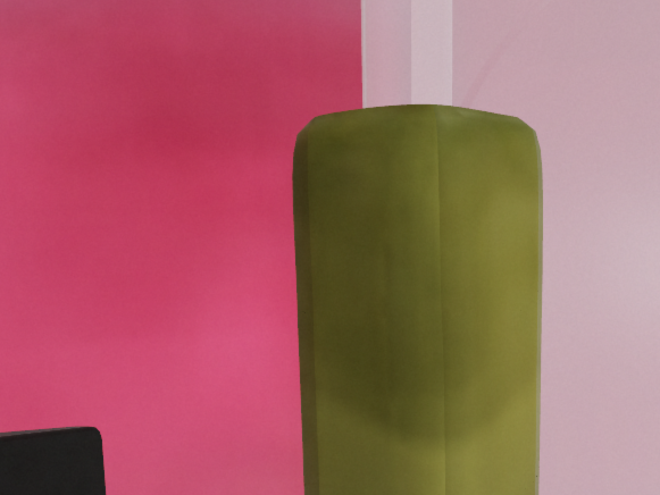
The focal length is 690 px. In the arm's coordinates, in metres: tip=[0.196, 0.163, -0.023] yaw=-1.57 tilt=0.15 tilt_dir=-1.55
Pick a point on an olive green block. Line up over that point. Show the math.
Olive green block: at (440, 491)
Where the gripper would land: (408, 386)
Error right in the picture ≈ 0.005 m
Error up in the picture ≈ -0.016 m
Picture right, in the arm's axes = (cos(yaw), sin(yaw)) = (cos(-1.57), sin(-1.57)) = (0.001, -1.000)
Picture up, in the arm's axes = (-sin(yaw), cos(yaw)) = (1.000, 0.001)
Move = error right × picture right + error up × picture up = 0.005 × (0.001, -1.000) + (-0.016) × (1.000, 0.001) = (-0.016, -0.005) m
New position = tip + move = (0.196, 0.163) + (-0.016, -0.005) = (0.180, 0.158) m
Distance to move = √((-0.016)² + (-0.005)²) = 0.017 m
Lined up already (within 0.02 m)? 0.017 < 0.02, so yes
